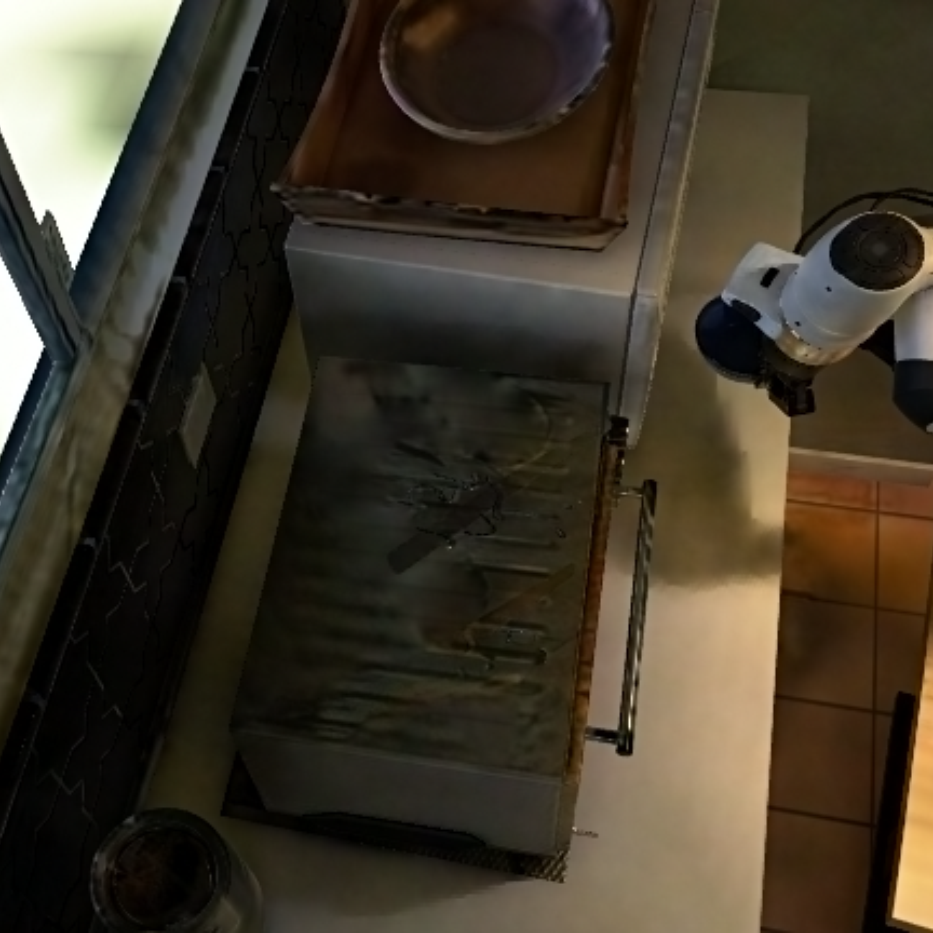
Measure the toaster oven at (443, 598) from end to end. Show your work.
True size ≈ 47.9 cm
Edge pixels: (421, 846), (465, 369)
Apparent size = √((465 - 421)² + (846 - 369)²) = 479 px
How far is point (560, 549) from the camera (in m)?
1.252
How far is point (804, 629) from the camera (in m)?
2.430
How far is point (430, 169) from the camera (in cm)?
145.2
